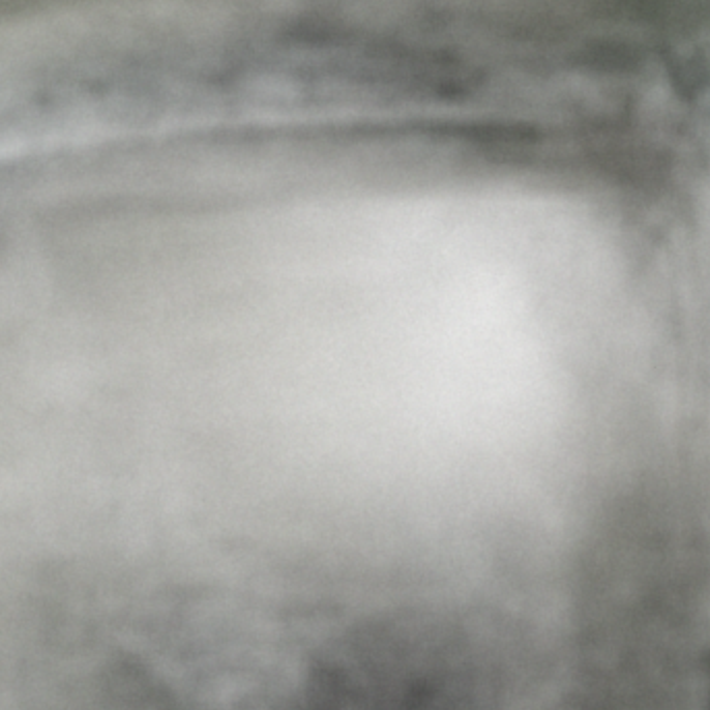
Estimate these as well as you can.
Prompt: How far apart, point to point, are the surface at (613, 572) and the surface at (332, 433)?
(A) 1.5 in (B) 2.4 in
Response: (B) 2.4 in

Prompt: I need the actual distance from the surface at (355, 129) to the surface at (448, 303), not the on-screen one.
(A) 0.7 in (B) 0.4 in (C) 0.2 in (D) 1.4 in
Response: (D) 1.4 in

Prompt: How far back from the lens is the surface at (448, 303)?
(A) 10.3 in (B) 5.7 in
Response: (B) 5.7 in

